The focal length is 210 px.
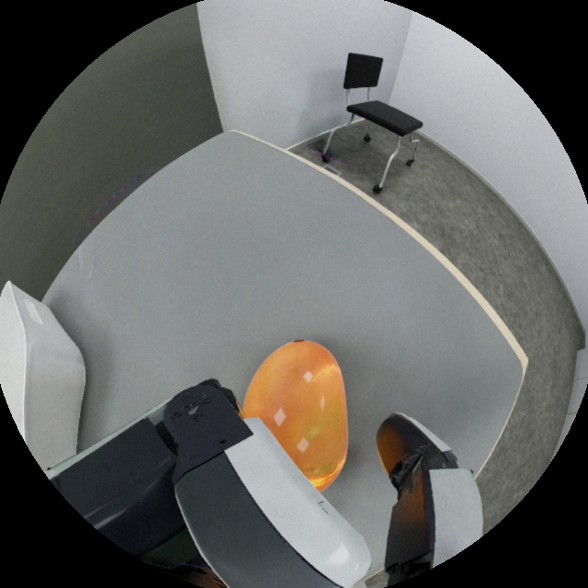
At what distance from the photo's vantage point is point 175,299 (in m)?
0.176

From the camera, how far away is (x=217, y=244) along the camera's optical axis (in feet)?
0.647

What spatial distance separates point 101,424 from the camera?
126 millimetres

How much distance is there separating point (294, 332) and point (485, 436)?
0.830 ft

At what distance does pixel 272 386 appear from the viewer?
0.346ft

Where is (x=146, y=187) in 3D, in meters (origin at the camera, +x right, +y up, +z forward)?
(-0.220, 0.158, 0.235)

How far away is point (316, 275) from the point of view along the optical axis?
0.187 meters

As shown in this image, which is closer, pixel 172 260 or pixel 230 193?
pixel 172 260

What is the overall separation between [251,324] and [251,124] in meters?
1.325

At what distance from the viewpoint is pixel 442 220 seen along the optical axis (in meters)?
1.223

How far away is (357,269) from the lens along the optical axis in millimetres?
190

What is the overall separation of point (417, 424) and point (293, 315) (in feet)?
0.403

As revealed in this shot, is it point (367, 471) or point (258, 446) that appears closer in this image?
point (258, 446)

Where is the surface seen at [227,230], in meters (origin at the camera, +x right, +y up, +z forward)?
(-0.068, 0.066, 0.203)

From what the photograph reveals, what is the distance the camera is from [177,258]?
192 millimetres

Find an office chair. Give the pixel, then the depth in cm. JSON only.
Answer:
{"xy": [367, 71], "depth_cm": 76.3}

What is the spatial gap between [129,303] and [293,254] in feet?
0.585

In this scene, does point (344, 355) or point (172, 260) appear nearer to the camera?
point (344, 355)
